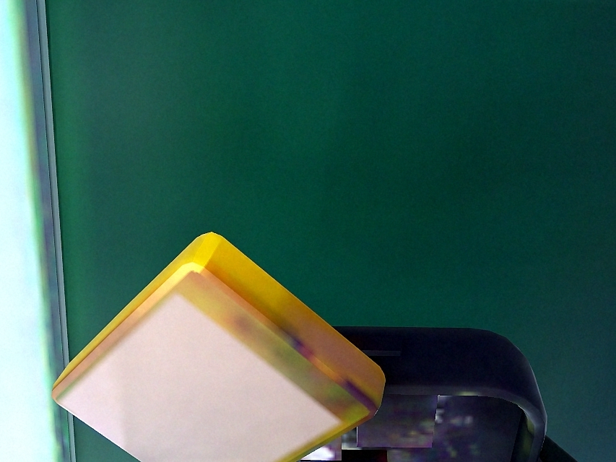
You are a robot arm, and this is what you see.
<question>How far is pixel (58, 0) from where the picture was taken in inches?</question>
<answer>4.8 inches</answer>
<question>Guess how far pixel (169, 247) is from the lens. Report lengths in inches.</question>
<answer>6.0 inches</answer>
<question>does pixel (274, 425) sit further than 4.9 inches away from the lens</question>
<answer>no</answer>
<question>How far does the camera sit from pixel (560, 320) in inches?</question>
<answer>6.2 inches</answer>
<question>Depth estimate for pixel (252, 148), please. Report lengths in inches.</question>
<answer>5.3 inches</answer>
<question>From where this photo was taken, how far away is pixel (169, 154) in inches?</question>
<answer>5.4 inches</answer>
<question>Measure the straight-line distance from pixel (58, 0) to pixel (169, 247). Report lengths in inches.</question>
<answer>2.2 inches</answer>
